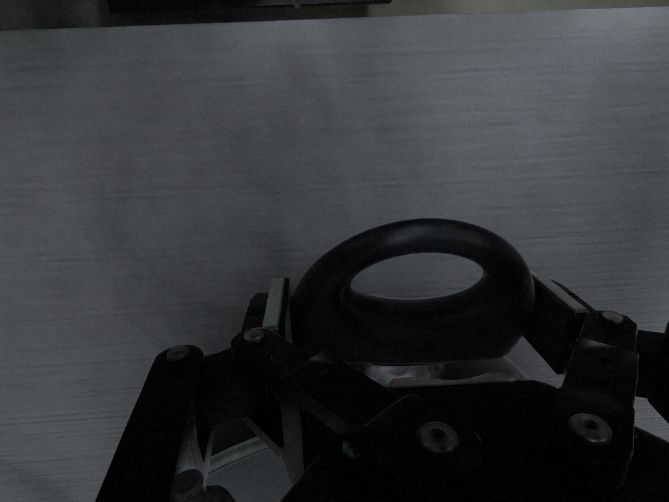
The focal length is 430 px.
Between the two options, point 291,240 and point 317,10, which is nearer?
point 291,240

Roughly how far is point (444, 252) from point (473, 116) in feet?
0.403

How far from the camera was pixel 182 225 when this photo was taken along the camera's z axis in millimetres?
229

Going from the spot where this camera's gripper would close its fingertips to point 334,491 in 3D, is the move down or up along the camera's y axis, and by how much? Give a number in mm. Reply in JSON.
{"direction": "down", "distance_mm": 28}

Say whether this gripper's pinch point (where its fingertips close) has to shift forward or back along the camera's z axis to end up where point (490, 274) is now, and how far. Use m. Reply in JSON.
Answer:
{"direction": "back", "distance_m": 0.042}

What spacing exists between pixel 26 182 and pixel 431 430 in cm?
23.4

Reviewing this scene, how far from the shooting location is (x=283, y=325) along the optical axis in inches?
4.78

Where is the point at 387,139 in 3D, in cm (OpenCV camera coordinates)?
(2.7, -5.6, 21.9)

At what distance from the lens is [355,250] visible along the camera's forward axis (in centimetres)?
12.1

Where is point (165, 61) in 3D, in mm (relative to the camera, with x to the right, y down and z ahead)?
(-78, -88, 201)

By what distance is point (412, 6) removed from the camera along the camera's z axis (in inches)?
39.82

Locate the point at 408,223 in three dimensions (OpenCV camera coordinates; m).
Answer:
(0.021, -0.008, 0.121)

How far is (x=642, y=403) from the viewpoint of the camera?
0.947ft

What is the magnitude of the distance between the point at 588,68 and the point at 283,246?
17.7cm

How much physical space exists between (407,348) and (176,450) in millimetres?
80

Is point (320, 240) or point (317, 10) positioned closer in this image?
point (320, 240)

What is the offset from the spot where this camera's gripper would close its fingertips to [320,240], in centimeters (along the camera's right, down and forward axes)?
(-3.2, -1.8, 6.4)

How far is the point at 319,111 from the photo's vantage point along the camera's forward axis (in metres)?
0.212

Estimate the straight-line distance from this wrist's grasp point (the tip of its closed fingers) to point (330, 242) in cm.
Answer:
7.2

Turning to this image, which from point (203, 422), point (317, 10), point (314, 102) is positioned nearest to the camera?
point (203, 422)

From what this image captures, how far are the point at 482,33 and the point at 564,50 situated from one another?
0.136ft

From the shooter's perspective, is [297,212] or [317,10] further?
[317,10]

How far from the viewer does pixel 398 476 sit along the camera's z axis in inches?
2.77

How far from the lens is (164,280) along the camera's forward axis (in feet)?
0.786

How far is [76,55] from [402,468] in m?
0.220

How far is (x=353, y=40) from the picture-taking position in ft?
0.662

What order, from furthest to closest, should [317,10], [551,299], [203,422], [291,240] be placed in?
[317,10] > [291,240] > [551,299] > [203,422]
